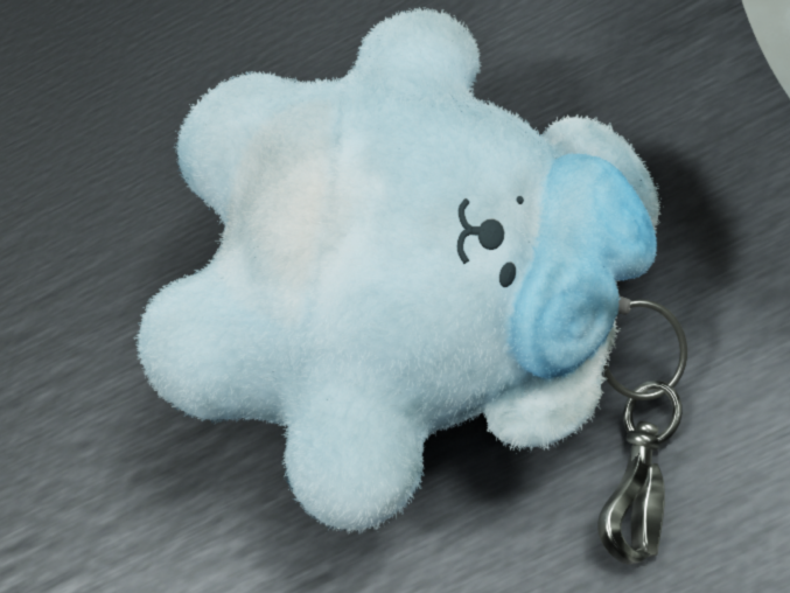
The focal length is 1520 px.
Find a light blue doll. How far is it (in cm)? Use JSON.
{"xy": [442, 259], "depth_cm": 25.8}
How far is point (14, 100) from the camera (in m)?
0.363
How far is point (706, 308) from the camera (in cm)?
29.0
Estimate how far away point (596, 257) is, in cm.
26.5
